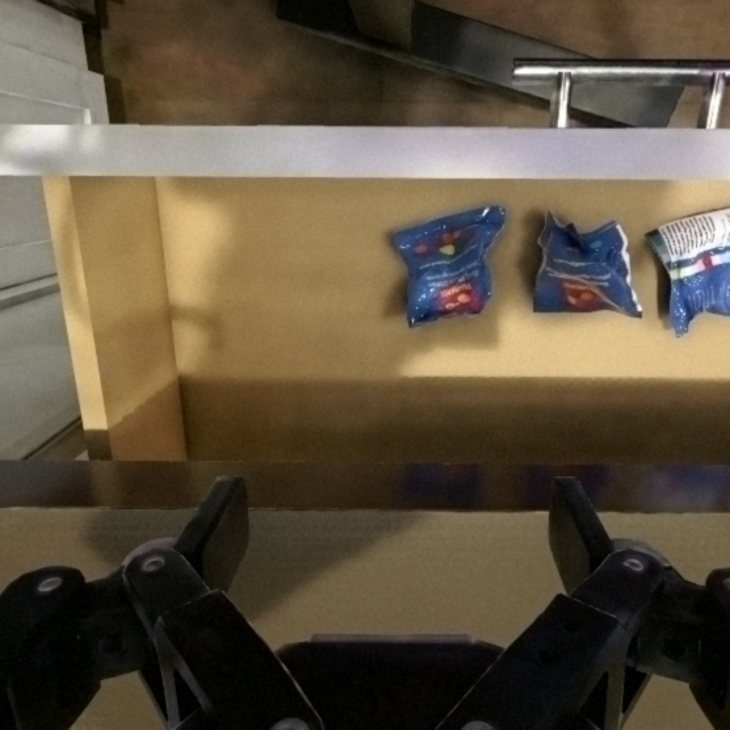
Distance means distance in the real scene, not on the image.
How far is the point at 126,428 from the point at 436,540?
0.612 ft

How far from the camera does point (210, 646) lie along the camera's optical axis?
0.098 metres

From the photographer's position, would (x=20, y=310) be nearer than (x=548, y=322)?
No

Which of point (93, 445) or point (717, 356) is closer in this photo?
point (93, 445)

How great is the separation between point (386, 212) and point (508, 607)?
0.747ft

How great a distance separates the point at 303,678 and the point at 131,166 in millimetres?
205

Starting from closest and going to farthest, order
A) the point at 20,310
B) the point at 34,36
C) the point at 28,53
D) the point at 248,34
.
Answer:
the point at 20,310
the point at 28,53
the point at 34,36
the point at 248,34

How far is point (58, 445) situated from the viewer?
12.59 inches

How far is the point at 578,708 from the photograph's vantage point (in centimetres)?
8.9

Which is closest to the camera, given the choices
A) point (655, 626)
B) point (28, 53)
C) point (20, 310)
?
point (655, 626)

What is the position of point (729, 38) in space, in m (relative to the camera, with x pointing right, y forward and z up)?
(0.631, 0.959, 0.564)

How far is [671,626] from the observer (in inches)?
4.42

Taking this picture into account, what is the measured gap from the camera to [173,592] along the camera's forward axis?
116 millimetres

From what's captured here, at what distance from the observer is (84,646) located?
0.122 m

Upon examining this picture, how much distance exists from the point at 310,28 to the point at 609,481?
3.080ft

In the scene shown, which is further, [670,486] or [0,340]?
[0,340]

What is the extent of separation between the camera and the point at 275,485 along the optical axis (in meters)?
0.246

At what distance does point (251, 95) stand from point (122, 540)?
3.234 ft

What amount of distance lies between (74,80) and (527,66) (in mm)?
789

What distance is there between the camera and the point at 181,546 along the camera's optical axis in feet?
0.446

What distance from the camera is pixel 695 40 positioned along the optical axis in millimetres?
964

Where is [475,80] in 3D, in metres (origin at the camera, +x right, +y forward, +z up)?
(0.186, 0.955, 0.473)

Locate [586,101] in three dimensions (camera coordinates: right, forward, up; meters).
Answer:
(0.366, 0.933, 0.434)
